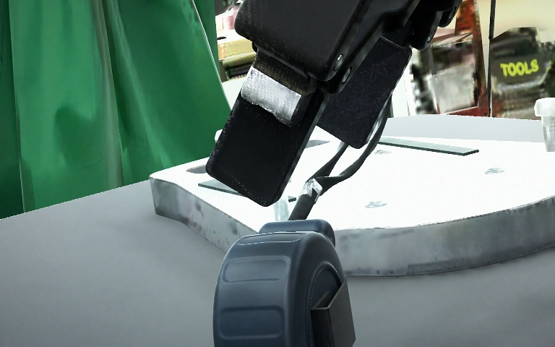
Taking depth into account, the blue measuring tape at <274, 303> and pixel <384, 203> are nine inches apart.
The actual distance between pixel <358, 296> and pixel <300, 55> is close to ten inches.
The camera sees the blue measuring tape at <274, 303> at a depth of seventeen inches.
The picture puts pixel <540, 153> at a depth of twenty-eight inches.
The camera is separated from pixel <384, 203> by twenty-six inches.
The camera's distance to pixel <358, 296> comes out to twenty-four inches.
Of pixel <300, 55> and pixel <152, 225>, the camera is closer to pixel <300, 55>.
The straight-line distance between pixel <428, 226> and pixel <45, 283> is eight inches.
